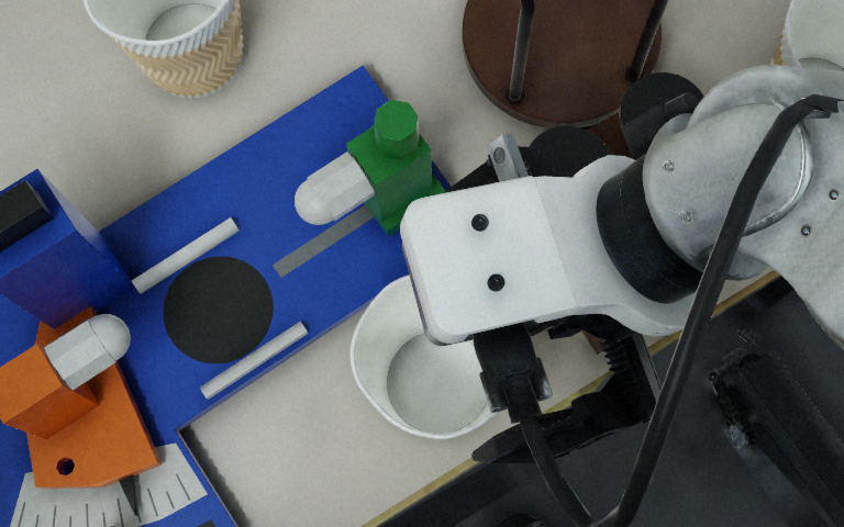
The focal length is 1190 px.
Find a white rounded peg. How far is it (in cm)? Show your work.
Pixel: (80, 356)
Endpoints: (77, 326), (105, 369)
Span in the image = sqrt((105 - 77)**2 + (369 - 326)**2) = 51 px
True span ~ 2.2 cm
Depth = focal length * true span / span in the image = 1190 * 2.2 / 51 = 51.3 cm
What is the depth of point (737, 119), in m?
0.35
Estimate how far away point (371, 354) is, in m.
0.54
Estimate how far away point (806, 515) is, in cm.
132.2
